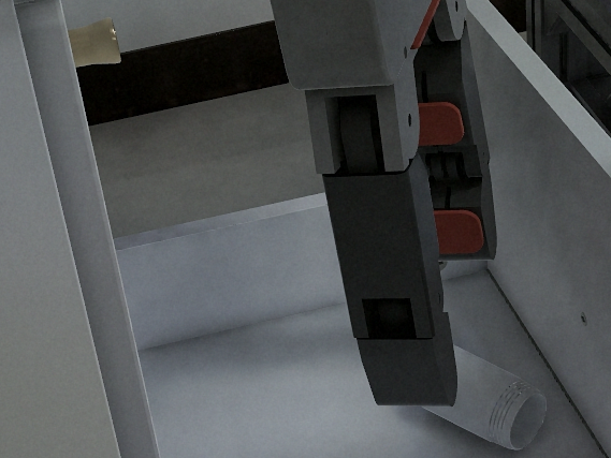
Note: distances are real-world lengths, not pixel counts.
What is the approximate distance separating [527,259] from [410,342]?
0.199 metres

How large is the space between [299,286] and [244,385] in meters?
0.080

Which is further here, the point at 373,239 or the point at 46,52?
the point at 373,239

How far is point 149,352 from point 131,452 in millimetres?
415

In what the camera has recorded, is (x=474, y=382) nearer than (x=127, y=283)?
Yes

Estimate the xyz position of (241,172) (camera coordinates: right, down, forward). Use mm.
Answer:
(-77, -68, 1752)

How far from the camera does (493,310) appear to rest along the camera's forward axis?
931mm

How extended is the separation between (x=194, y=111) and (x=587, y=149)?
3.934ft

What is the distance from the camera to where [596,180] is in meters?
0.731

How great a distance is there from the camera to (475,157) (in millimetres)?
797

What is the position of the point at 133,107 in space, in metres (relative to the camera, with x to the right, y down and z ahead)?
(-0.223, -0.157, 1.892)

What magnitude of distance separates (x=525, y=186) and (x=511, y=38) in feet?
0.283

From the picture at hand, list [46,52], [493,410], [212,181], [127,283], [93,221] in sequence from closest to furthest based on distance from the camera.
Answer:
[46,52]
[93,221]
[493,410]
[127,283]
[212,181]

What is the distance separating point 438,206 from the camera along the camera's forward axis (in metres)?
0.814

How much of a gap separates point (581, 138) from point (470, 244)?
0.347 ft

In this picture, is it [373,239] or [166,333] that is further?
[166,333]

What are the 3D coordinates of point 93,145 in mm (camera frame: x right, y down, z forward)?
(-267, -106, 1846)

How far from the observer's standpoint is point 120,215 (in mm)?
1700

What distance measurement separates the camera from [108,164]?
1801 mm

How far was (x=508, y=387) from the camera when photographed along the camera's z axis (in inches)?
31.79

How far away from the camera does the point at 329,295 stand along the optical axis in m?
0.947

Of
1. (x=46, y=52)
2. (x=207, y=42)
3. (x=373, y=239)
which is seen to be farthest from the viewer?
(x=207, y=42)

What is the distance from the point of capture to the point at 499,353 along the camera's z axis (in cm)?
89.5
